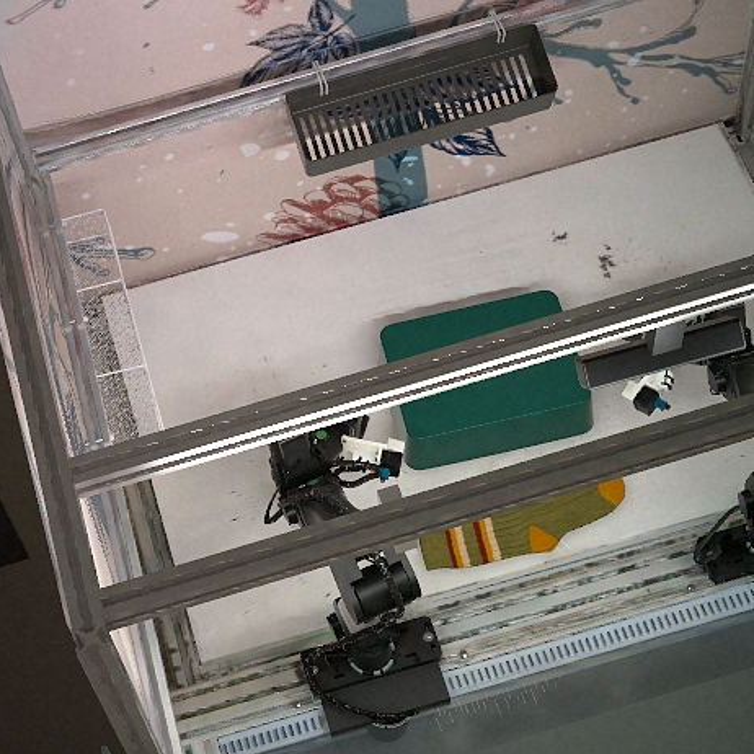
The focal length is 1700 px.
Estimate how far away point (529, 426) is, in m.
2.623
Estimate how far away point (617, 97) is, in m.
2.869
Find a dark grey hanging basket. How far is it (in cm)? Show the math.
Location: (456, 62)
Edge pixels: (290, 126), (545, 52)
Apparent span = sqrt((545 - 290)^2 + (126 - 52)^2) = 266 px
True span ≈ 40.5 cm
Distance from the camera = focal length * true span / apparent span = 1700 * 40.5 / 266 = 258.8 cm
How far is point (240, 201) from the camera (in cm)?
284.2
